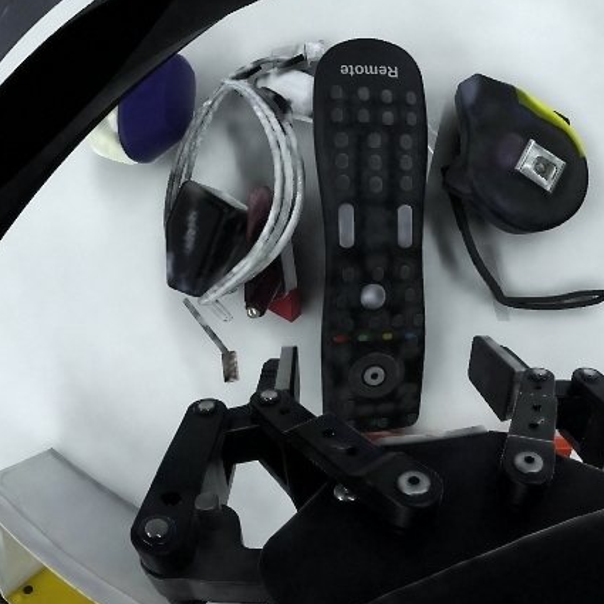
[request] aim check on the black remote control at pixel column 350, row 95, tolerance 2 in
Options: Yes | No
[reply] No
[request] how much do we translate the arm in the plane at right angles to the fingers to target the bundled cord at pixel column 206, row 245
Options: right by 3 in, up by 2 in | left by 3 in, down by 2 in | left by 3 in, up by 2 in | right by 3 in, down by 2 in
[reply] left by 3 in, up by 2 in
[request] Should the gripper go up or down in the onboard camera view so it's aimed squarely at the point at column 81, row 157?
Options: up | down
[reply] up
